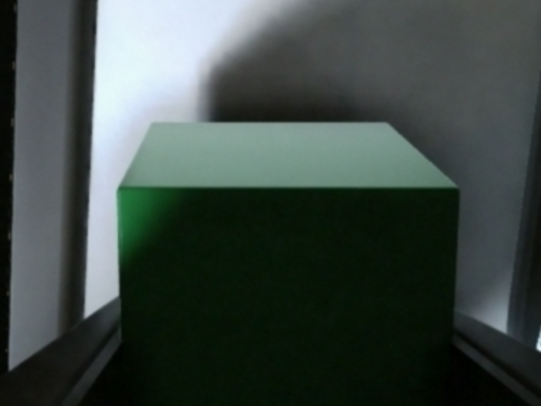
Can you tell if point [85, 161] is closer to the camera than point [184, 317]? Answer yes or no.
=> no
Looking at this photo, what's the depth of point [174, 238]? No need to be exact. Don't use digits.
=> eight centimetres
Need depth of point [197, 64] from the camera. No need to be exact. Don't use digits.
=> twelve centimetres
